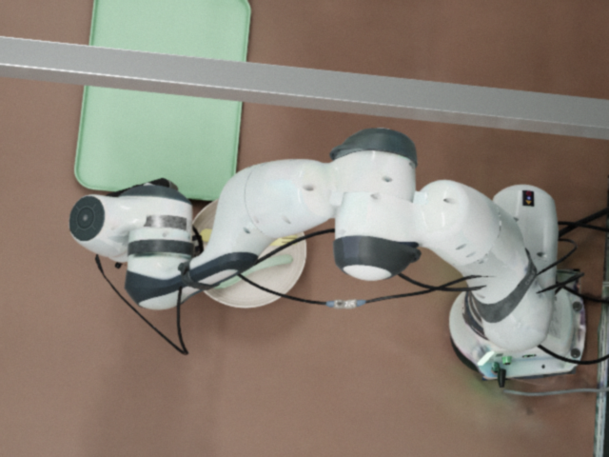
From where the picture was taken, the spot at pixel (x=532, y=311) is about eleven feet away.
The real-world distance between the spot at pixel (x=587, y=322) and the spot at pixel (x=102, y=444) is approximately three feet.
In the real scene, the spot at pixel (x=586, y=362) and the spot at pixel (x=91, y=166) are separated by three feet, point to point.
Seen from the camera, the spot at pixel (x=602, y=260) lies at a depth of thirteen feet.
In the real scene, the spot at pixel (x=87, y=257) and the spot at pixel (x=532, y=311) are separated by three feet, point to point.
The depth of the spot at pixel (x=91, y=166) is thirteen feet.
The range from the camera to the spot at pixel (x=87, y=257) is thirteen feet.
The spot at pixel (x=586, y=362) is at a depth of twelve feet.
